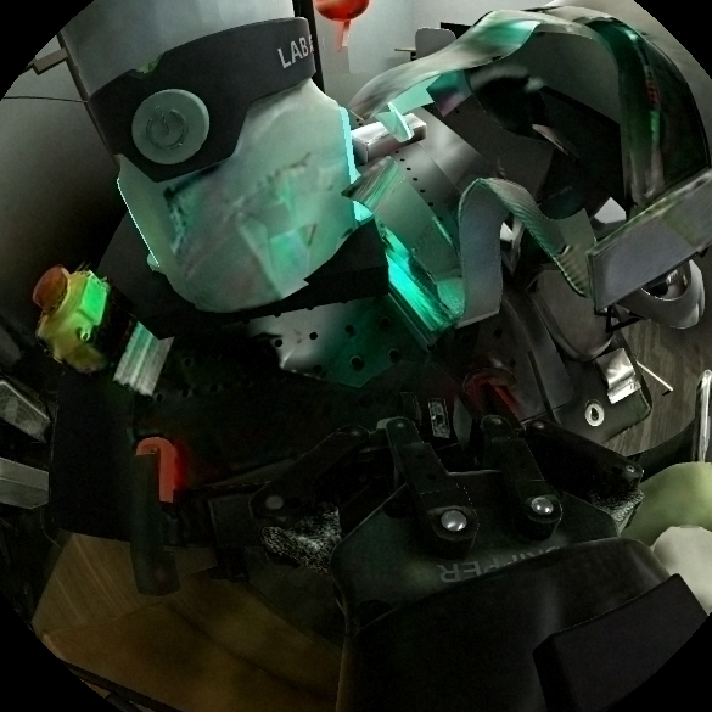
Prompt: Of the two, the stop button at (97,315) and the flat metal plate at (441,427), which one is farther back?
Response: The stop button.

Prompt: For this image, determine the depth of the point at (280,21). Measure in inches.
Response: 2.5 inches.

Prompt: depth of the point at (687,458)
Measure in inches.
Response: 4.9 inches.

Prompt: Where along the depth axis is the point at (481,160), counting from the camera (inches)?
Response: 13.3 inches.

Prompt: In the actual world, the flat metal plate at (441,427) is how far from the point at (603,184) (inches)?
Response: 7.2 inches.

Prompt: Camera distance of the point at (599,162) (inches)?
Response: 4.0 inches.

